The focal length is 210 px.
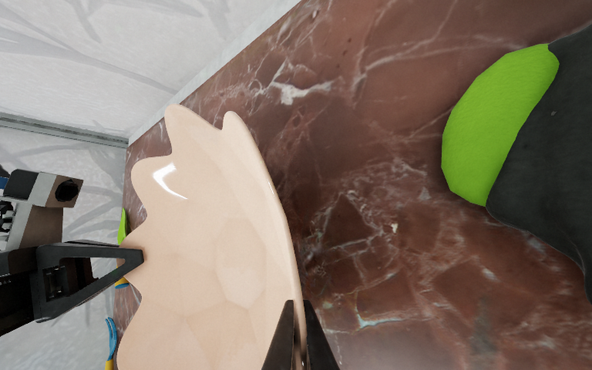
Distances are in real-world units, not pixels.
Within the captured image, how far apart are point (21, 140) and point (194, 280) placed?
2.346ft

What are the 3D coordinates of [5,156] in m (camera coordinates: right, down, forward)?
(-0.720, -0.070, 0.514)

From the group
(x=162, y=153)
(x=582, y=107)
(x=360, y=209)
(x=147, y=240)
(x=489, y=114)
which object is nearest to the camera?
(x=582, y=107)

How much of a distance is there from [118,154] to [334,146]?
31.66 inches

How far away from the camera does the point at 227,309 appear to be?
19.3cm

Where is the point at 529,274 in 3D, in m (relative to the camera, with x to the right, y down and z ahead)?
(0.116, 0.045, 0.104)

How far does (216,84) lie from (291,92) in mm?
169

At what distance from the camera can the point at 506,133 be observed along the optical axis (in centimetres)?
9.2

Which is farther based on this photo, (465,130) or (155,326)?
(155,326)

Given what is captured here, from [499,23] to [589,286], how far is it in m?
0.137

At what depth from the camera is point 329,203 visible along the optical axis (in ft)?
0.586

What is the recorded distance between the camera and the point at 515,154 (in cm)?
8.9

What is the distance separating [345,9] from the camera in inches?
7.29

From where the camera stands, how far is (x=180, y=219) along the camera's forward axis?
0.226m

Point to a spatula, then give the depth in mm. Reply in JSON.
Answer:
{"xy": [122, 223], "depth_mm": 583}

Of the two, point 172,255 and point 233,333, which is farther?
point 172,255

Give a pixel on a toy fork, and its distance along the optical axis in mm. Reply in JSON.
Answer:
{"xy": [109, 364], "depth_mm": 515}

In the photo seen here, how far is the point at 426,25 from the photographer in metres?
0.143

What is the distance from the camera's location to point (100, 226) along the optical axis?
63.3 centimetres
